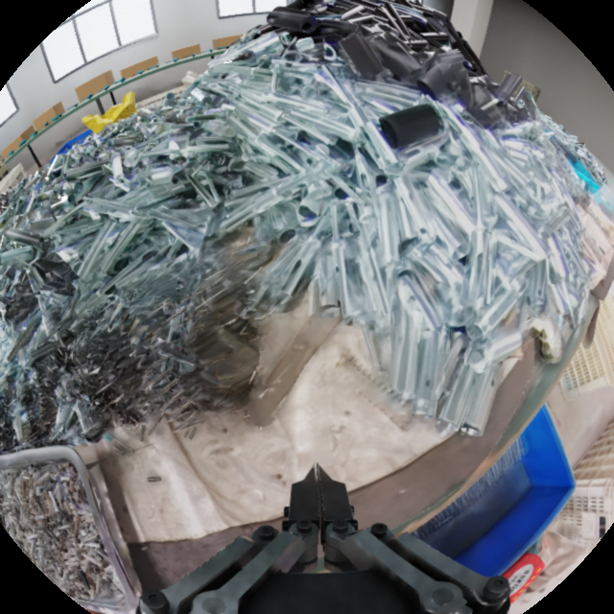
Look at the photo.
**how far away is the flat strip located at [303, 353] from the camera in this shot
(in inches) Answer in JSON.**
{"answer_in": 8.4}

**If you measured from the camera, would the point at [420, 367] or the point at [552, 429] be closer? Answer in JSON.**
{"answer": "point at [420, 367]"}

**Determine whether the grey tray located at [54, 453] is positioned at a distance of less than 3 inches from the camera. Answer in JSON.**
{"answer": false}

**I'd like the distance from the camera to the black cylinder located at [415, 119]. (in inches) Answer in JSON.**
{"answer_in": 6.5}

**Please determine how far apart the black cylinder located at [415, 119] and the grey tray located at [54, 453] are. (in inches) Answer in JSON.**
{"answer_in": 17.4}

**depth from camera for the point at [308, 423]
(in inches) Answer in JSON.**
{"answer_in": 7.4}

